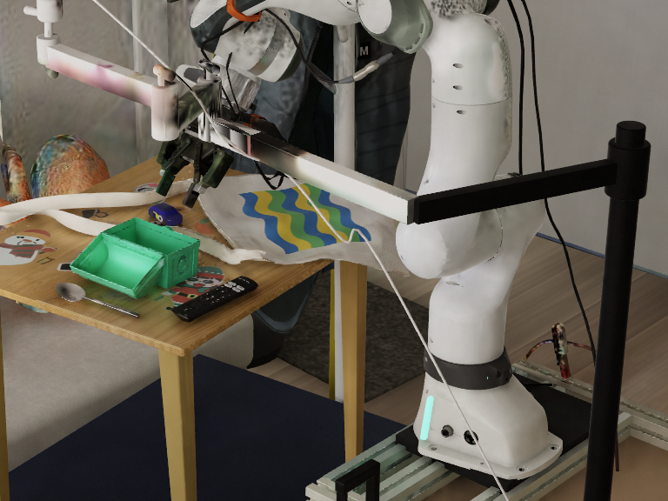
Which object, the green box at (136, 254) or the point at (418, 346), has more distance to the camera? the point at (418, 346)
If I'm looking through this camera, how far away is the silver spoon at (70, 292)? 2.57 m
depth of the toy car at (156, 210) 2.83 m
